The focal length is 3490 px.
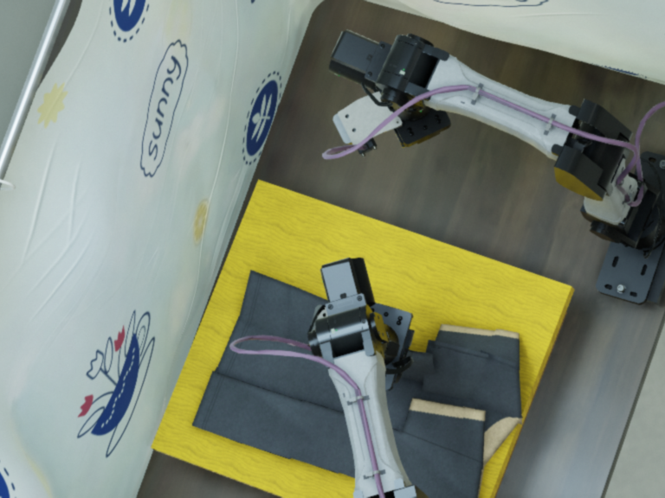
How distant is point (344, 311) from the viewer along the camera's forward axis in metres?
4.248

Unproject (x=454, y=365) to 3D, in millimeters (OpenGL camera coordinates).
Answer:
(157, -150, -4507)

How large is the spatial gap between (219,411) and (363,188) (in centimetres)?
37.9

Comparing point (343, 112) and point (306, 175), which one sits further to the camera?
point (306, 175)

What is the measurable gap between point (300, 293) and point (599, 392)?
1.361 feet

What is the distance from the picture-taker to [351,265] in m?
4.302

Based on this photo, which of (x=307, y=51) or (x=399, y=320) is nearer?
(x=399, y=320)

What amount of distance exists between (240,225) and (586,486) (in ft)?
1.904

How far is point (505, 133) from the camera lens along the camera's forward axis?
4.712m

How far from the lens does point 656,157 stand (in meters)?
4.610

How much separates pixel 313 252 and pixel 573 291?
1.160 ft

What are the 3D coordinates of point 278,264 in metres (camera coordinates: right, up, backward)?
(-0.072, -0.021, -4.646)

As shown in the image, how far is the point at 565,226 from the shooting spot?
4.659 meters

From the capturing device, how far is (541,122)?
417.1 cm

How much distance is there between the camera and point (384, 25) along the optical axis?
4794 millimetres

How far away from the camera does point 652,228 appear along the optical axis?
4529mm

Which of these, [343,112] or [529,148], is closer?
[343,112]

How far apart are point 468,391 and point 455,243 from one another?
258 mm

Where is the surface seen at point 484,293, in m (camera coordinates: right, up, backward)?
(0.199, -0.058, -4.562)

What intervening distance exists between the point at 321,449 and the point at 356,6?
2.129ft

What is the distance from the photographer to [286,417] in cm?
458.4
